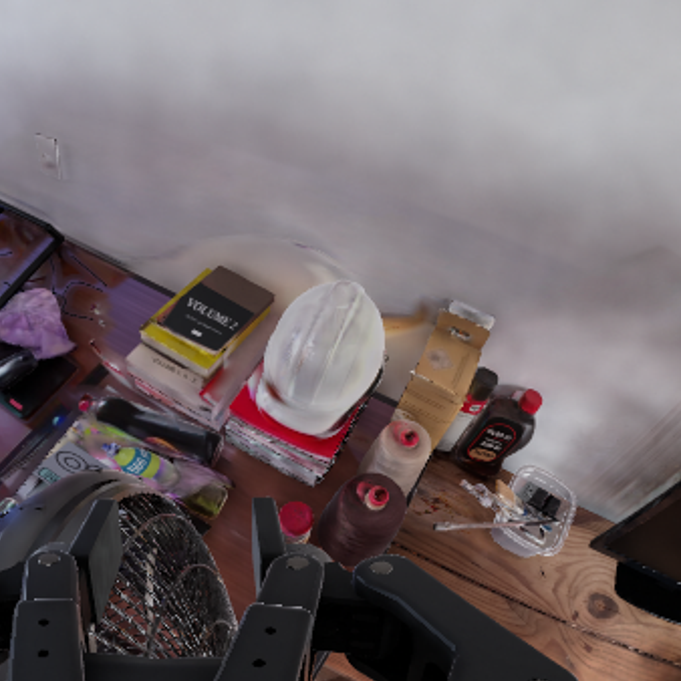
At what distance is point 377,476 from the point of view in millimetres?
839

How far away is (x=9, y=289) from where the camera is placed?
3.595 feet

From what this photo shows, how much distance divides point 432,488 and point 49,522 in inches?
37.41

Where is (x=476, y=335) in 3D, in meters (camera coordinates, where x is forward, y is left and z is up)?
(0.939, -0.250, 0.008)

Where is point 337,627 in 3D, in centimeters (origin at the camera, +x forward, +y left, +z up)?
(10.4, -0.2, -6.3)

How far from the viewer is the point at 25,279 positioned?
113.4 centimetres

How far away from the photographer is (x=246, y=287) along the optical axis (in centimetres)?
108.3

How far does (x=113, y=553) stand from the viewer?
133 millimetres

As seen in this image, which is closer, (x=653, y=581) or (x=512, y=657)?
(x=512, y=657)

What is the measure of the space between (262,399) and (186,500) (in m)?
0.222

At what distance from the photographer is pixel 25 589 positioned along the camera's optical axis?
8.5 centimetres

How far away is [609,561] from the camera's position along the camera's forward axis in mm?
1043

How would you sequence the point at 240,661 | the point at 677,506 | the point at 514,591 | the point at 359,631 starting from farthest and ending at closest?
the point at 514,591 → the point at 677,506 → the point at 359,631 → the point at 240,661

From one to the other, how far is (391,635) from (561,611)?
1.093 metres

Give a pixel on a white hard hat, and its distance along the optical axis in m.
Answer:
(333, 359), 0.809 m

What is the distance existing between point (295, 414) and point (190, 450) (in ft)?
0.668

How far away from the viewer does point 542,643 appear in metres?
0.901

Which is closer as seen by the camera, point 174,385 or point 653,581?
point 174,385
